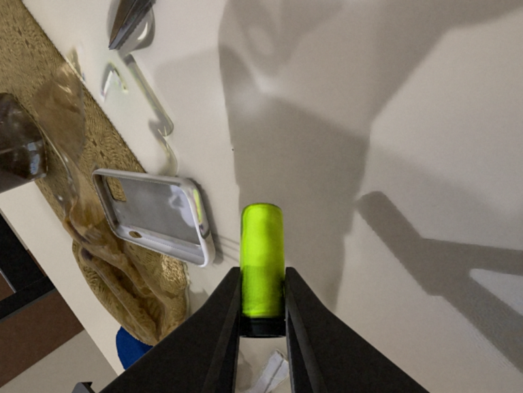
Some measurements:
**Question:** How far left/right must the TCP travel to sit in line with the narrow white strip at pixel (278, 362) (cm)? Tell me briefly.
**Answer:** Close to 1.3 cm to the right.

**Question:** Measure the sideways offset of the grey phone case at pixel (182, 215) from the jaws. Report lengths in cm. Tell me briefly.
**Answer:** Around 6.2 cm to the left.

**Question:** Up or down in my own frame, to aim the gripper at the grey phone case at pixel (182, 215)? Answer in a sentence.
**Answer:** Go down.

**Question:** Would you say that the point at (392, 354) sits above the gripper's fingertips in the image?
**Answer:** No.

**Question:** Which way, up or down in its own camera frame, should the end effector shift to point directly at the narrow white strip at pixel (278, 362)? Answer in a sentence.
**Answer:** Nudge it down.

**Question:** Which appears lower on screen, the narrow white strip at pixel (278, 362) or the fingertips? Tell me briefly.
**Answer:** The narrow white strip at pixel (278, 362) is lower in the photo.

